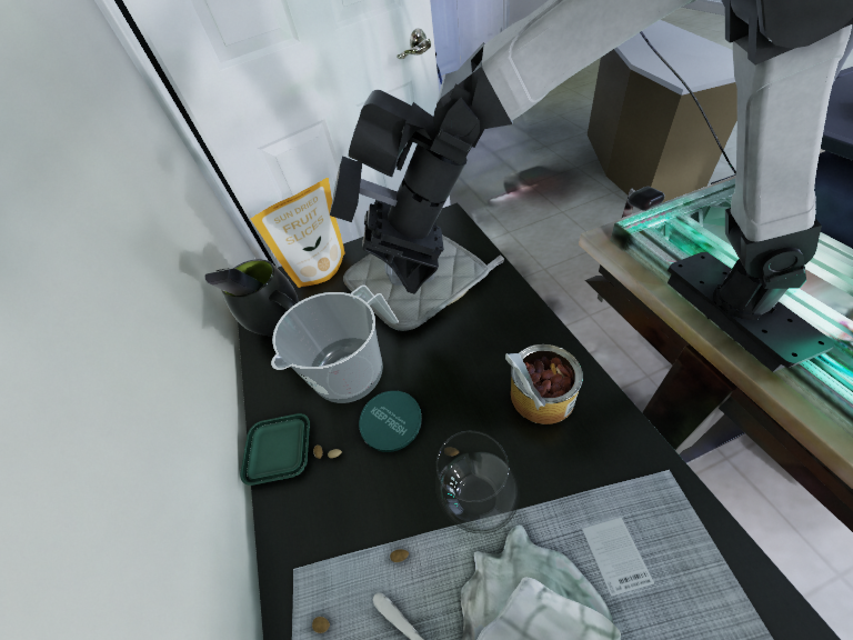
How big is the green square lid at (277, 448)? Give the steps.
Actual size ≈ 9.2 cm
Endpoints: (243, 455), (308, 442)
Size in the image = √((308 − 243)² + (455 − 442)²) = 66 px
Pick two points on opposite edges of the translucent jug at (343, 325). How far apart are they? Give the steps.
Actual size ≈ 15.6 cm
Endpoints: (308, 383), (367, 287)
Size in the image = √((367 − 308)² + (383 − 287)²) = 113 px
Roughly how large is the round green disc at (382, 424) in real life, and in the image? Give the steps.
Actual size ≈ 8.7 cm
Endpoints: (362, 435), (419, 406)
Size in the image = √((419 − 362)² + (435 − 406)²) = 64 px
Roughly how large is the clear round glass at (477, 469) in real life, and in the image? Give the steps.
Actual size ≈ 10.2 cm
Endpoints: (477, 431), (477, 533)
Size in the image = 533 − 431 = 102 px
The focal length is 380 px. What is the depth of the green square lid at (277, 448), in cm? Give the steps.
Distance from the camera = focal length × actual size ÷ size in the image = 380 × 9.2 ÷ 66 = 53.0 cm
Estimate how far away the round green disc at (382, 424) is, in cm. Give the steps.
Distance from the camera = focal length × actual size ÷ size in the image = 380 × 8.7 ÷ 64 = 51.7 cm
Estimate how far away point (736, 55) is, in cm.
33.2
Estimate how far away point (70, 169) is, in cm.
41.2
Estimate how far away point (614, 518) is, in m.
0.421
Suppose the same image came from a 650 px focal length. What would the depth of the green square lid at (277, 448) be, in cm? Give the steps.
Distance from the camera = focal length × actual size ÷ size in the image = 650 × 9.2 ÷ 66 = 90.6 cm
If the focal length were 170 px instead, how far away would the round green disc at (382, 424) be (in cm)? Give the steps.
Distance from the camera = focal length × actual size ÷ size in the image = 170 × 8.7 ÷ 64 = 23.1 cm
